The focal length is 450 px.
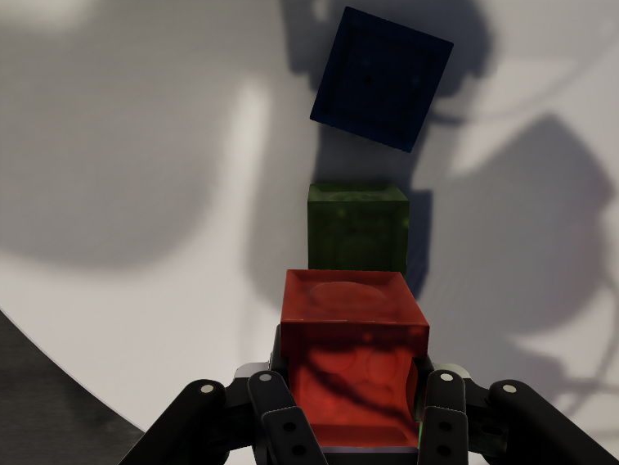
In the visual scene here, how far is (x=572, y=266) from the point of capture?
0.977 feet

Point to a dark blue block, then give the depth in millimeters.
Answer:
(365, 85), 220 millimeters

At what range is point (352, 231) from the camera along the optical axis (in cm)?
24.3

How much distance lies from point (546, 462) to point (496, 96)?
0.687ft

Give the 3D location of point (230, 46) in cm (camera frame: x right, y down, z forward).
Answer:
(-4.7, -11.0, 26.4)

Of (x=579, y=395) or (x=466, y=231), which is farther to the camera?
(x=579, y=395)

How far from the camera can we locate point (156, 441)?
0.398ft

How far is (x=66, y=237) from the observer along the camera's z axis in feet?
0.987

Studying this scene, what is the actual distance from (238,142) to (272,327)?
5.13 inches

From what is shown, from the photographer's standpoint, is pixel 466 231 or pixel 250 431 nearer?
pixel 250 431

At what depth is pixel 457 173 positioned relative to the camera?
282 mm

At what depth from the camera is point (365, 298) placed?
0.186 meters

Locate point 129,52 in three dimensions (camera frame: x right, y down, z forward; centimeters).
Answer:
(-10.7, -10.7, 26.6)

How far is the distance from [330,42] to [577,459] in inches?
9.10

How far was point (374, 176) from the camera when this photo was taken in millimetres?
284

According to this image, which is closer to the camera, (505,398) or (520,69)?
(505,398)

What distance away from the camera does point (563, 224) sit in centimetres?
29.0

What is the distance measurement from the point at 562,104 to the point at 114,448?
1.400 metres
